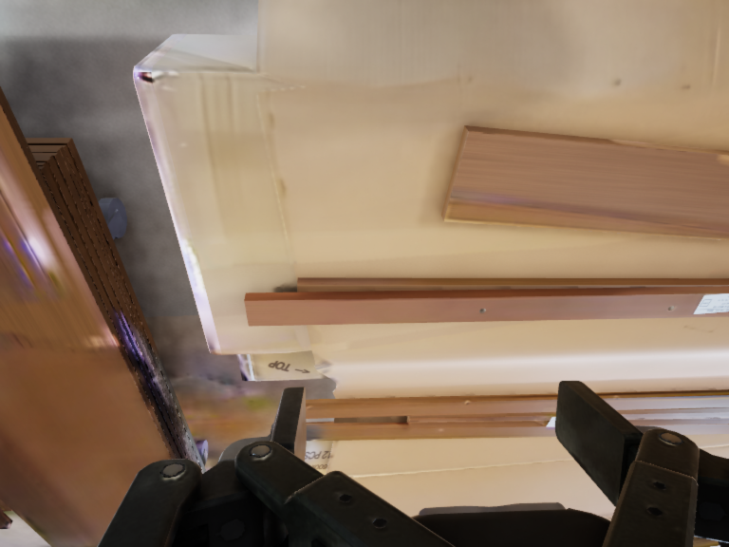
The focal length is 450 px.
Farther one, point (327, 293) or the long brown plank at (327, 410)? The long brown plank at (327, 410)
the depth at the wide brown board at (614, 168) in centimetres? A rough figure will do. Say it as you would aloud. Fifty-three centimetres
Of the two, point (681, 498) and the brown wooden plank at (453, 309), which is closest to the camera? Point (681, 498)
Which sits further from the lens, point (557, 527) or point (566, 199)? Point (566, 199)
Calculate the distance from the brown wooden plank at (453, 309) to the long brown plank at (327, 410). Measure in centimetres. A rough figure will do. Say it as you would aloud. Fifty-five centimetres
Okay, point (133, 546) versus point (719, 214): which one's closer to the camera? Point (133, 546)
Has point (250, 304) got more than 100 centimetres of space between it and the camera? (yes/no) No
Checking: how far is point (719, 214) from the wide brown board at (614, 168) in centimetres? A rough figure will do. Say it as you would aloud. Eighteen centimetres
